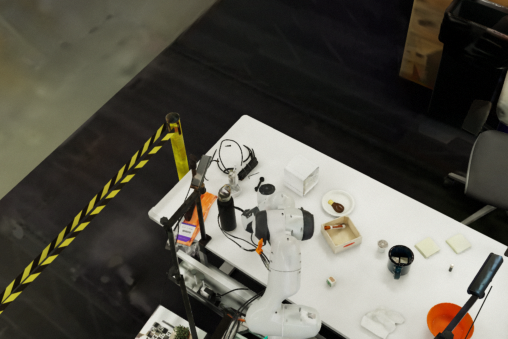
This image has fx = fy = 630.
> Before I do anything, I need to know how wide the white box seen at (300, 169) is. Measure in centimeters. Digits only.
18
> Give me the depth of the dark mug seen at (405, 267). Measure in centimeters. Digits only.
263
